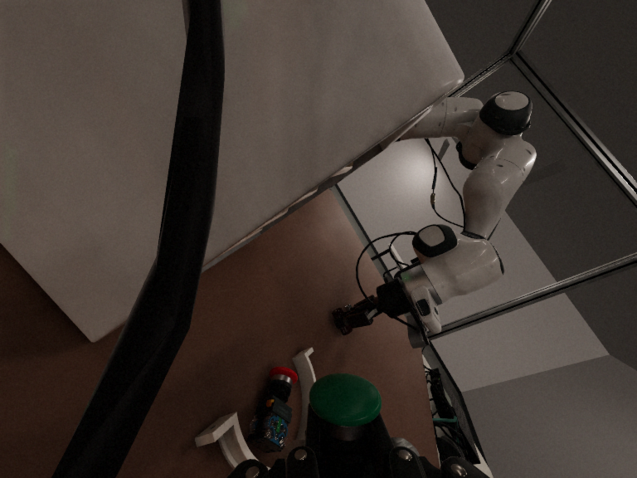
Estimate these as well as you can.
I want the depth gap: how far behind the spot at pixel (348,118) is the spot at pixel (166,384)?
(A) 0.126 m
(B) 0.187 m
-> (A)
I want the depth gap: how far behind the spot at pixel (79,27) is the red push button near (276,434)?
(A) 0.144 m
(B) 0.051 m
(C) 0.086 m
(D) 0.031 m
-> (A)
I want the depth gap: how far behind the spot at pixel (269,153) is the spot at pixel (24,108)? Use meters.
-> 0.022 m.
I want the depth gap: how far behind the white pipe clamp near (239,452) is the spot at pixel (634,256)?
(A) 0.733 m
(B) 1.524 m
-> (A)
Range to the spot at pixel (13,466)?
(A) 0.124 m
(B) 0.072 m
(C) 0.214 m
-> (A)
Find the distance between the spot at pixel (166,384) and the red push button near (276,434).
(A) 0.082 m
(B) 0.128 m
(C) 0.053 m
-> (B)
